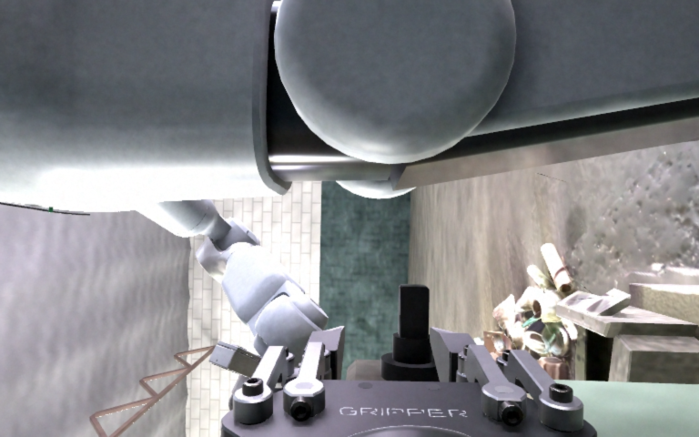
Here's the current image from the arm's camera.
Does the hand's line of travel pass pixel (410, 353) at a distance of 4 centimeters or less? yes
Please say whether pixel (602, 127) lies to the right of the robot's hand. yes
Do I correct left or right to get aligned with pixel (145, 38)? left
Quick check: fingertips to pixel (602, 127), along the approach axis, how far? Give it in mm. 87
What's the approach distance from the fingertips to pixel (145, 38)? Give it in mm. 72
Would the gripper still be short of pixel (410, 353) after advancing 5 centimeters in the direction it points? no
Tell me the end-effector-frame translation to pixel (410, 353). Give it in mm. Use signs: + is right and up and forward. 15, -23, 29
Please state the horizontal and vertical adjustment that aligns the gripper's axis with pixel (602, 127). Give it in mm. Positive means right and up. 148, 114
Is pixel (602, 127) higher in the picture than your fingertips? yes
